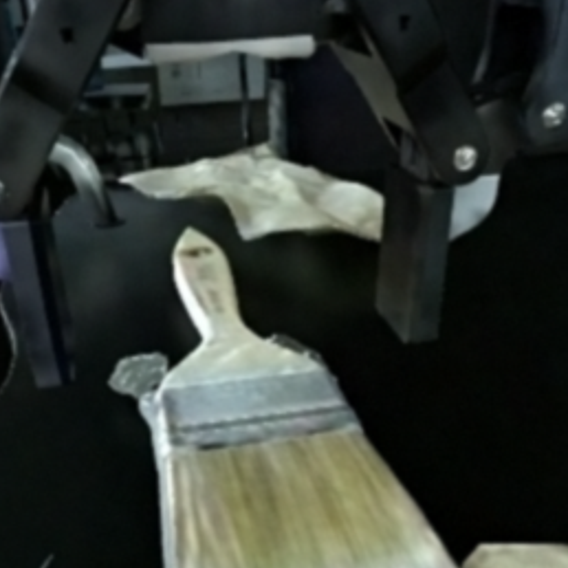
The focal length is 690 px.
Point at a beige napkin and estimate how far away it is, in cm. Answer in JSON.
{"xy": [260, 205], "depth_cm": 30.4}
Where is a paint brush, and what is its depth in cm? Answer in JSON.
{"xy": [265, 410], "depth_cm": 18.2}
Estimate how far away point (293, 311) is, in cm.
26.1
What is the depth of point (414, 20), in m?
0.12
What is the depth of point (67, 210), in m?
0.36
